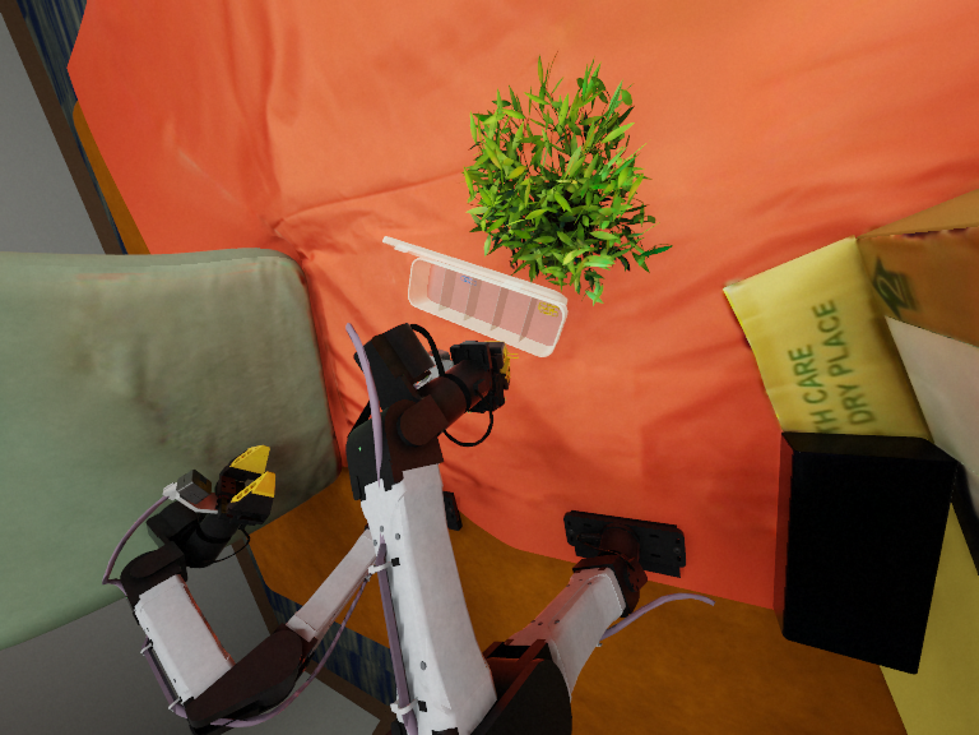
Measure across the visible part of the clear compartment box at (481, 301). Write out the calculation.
Physical span ≈ 28.5 cm
Opposite edges: (410, 277), (562, 328)
Span in the image = √((562 - 410)² + (328 - 277)²) = 160 px
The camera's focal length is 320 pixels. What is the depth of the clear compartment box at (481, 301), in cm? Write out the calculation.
Depth = focal length × physical span / span in the image = 320 × 28.5 / 160 = 57.0 cm
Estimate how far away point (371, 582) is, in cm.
106.4
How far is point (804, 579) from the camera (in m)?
0.425
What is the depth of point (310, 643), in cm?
49.1
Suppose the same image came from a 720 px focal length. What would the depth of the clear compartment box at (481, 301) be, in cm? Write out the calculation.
Depth = focal length × physical span / span in the image = 720 × 28.5 / 160 = 128.2 cm
